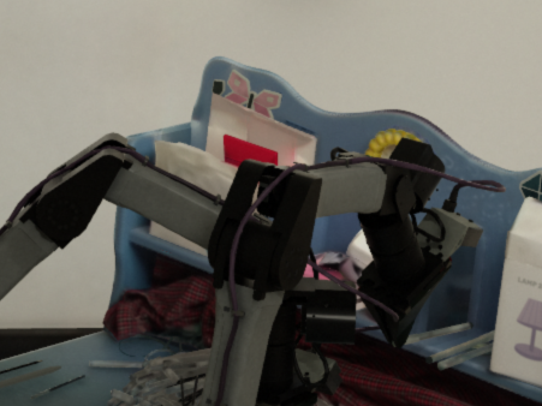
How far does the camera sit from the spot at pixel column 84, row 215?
Approximately 3.56 metres
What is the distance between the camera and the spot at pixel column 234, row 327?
Approximately 3.31 metres
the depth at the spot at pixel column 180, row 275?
Approximately 4.09 metres
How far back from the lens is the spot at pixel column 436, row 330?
Approximately 3.75 metres
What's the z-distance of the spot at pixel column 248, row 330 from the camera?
Approximately 3.31 metres
